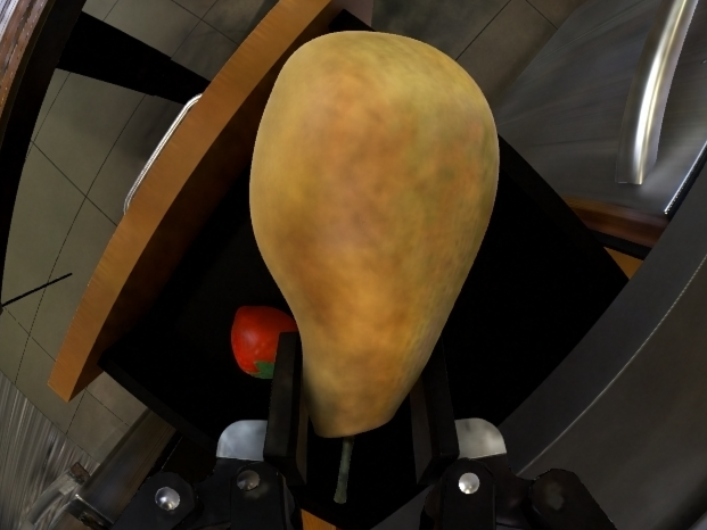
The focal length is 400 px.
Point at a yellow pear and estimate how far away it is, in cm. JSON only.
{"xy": [388, 141], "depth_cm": 6.7}
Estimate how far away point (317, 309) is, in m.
0.08
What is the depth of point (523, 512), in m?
0.07
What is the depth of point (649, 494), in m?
0.15
